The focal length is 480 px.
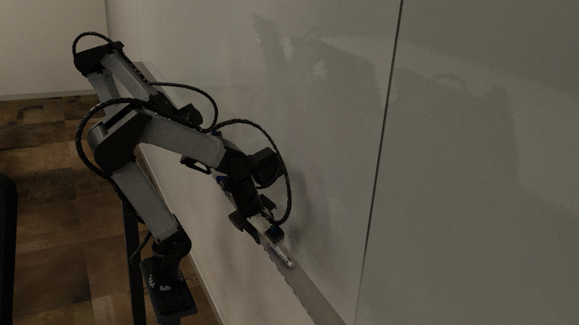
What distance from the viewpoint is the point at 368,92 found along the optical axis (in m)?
0.818

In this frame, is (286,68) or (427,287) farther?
(286,68)

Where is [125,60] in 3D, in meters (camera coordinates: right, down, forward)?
(-0.486, -0.303, 1.427)

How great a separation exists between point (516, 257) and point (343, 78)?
44.0cm

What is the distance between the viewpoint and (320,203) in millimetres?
1035

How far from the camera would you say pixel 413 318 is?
787 millimetres

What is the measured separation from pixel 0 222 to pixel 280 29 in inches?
27.29

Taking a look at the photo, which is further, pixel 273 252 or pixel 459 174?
pixel 273 252

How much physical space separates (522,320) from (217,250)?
1.540m

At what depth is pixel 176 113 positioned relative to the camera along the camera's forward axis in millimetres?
1427

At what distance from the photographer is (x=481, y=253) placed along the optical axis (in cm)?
63.4

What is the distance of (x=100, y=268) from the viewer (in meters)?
2.418

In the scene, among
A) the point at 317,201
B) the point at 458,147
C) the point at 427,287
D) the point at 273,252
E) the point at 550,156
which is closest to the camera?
the point at 550,156

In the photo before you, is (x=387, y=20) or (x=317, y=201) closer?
(x=387, y=20)

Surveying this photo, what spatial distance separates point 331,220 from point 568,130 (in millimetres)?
559

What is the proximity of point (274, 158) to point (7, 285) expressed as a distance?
58.1 cm

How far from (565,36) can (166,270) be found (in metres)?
0.852

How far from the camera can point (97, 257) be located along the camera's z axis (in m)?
2.499

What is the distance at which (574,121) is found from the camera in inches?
19.41

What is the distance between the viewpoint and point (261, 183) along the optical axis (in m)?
1.088

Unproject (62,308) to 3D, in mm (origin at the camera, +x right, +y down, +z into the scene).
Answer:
(-1017, 653, 2154)

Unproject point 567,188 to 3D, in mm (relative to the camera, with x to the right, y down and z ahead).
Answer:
(295, 28, 511)

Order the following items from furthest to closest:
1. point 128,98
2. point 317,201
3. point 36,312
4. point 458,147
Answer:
point 36,312
point 317,201
point 128,98
point 458,147
